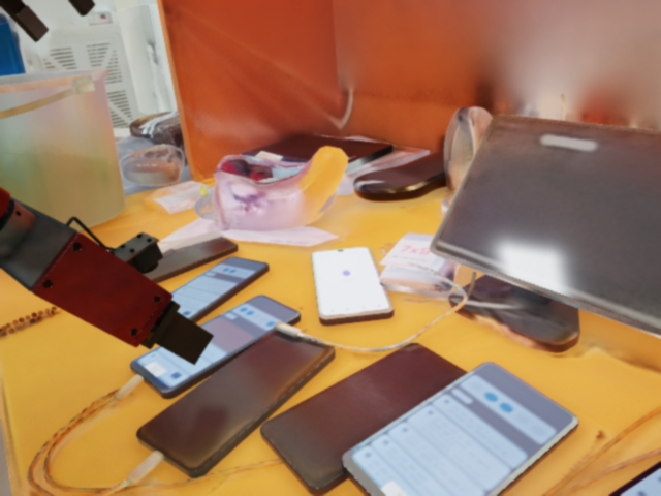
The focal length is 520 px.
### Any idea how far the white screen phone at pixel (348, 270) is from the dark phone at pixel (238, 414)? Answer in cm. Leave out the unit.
25.6

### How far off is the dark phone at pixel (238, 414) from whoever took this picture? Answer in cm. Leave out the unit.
40.4

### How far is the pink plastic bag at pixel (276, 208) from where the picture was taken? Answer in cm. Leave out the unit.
72.5

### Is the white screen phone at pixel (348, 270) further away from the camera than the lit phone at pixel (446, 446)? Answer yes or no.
yes

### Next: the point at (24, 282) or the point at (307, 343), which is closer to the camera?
point at (24, 282)

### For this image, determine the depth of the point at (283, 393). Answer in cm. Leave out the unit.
42.3

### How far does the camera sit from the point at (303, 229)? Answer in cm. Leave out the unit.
76.2

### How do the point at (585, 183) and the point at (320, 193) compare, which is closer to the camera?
point at (585, 183)

